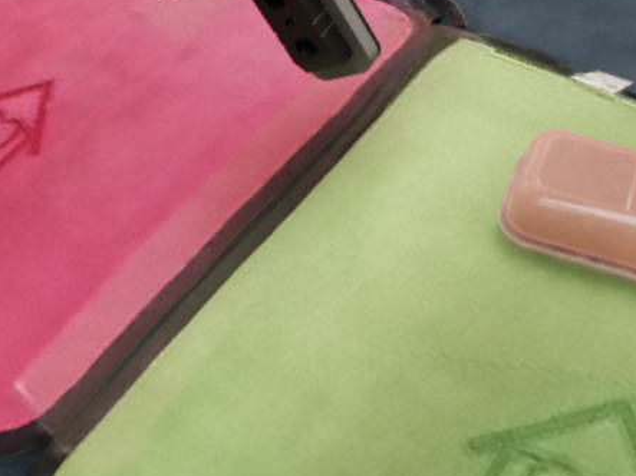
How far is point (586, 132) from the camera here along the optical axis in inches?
12.09

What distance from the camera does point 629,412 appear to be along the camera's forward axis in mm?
226

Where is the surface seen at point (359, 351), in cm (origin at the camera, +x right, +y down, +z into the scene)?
(1.4, 3.8, 25.2)

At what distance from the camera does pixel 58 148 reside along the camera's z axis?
0.332 metres

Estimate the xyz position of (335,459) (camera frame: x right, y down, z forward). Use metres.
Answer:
(0.005, 0.068, 0.228)

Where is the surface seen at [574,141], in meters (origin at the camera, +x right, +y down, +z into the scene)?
(0.095, -0.036, 0.269)

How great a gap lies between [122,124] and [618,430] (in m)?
0.244

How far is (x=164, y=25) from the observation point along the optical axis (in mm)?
386

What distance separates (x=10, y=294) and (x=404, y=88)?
0.189m

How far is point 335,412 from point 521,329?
0.069 meters

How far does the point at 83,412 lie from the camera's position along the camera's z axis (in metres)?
0.246

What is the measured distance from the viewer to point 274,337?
0.259 m

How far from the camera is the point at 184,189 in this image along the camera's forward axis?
306 mm

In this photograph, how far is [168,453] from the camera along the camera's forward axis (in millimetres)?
235

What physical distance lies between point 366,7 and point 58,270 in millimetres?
202

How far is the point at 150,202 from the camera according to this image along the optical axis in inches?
11.96
